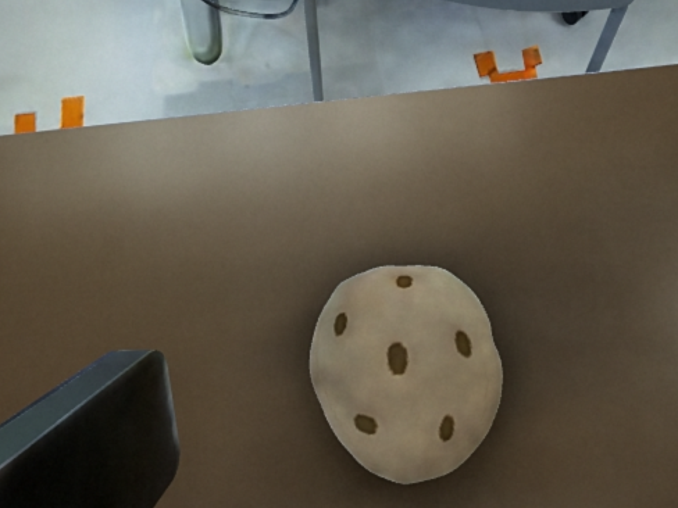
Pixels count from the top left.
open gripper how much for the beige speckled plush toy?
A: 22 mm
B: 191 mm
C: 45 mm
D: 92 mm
C: 45 mm
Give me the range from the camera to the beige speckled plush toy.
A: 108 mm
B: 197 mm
A: 108 mm
